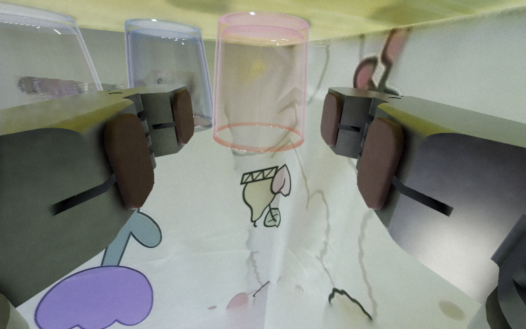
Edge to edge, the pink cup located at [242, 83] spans 0.07 m.
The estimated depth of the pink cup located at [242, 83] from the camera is 0.14 m.
